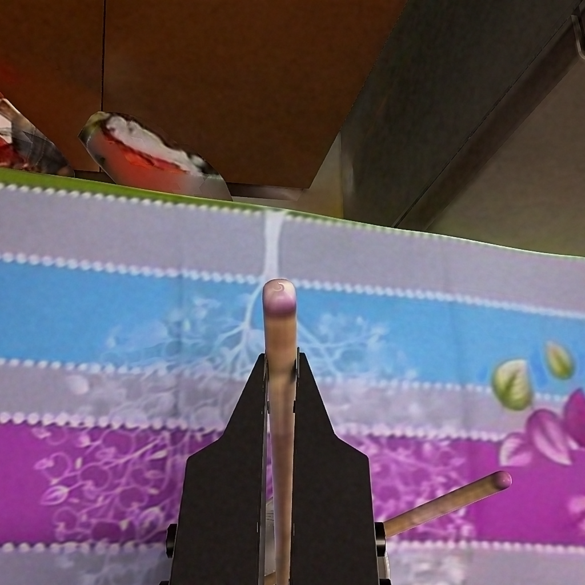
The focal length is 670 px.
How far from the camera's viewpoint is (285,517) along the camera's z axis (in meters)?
0.217

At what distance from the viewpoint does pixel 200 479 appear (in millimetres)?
107

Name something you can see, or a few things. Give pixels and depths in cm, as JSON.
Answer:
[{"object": "wooden chopstick", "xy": [416, 516], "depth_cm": 28.9}]

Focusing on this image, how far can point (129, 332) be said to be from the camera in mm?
476

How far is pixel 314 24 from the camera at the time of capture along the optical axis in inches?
38.09

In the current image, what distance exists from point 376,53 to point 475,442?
0.714 meters

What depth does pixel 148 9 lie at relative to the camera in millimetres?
916

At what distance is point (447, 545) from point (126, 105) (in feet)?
2.869

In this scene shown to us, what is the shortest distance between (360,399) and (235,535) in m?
0.406

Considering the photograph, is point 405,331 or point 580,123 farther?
point 580,123

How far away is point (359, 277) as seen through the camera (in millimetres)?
542

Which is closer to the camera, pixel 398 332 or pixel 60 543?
pixel 60 543

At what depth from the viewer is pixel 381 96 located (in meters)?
1.285

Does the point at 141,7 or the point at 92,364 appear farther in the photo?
the point at 141,7

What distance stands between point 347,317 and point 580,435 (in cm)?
21.0

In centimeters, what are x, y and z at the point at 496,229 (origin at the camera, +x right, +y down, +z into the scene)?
(30.6, -9.4, 100.0)

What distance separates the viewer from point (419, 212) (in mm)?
1044

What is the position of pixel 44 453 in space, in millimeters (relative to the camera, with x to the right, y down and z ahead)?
(-159, 104, 428)
